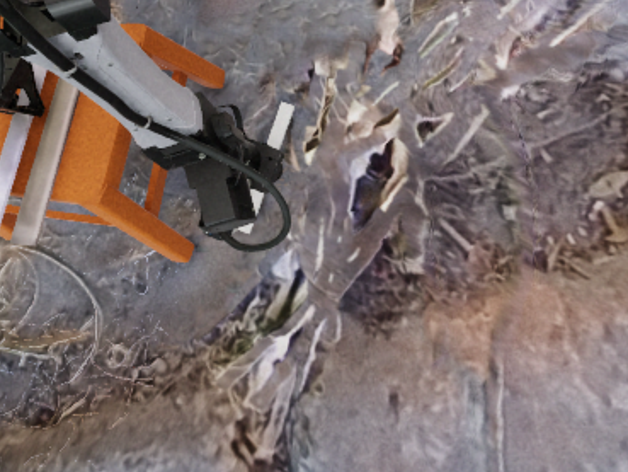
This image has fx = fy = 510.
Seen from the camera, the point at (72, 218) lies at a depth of 31 in.
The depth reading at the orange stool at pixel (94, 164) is 26 in.
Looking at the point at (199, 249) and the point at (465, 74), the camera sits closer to the point at (465, 74).
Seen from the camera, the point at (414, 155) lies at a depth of 30 in.
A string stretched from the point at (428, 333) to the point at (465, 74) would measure 16 in.
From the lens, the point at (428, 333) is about 31 in away.
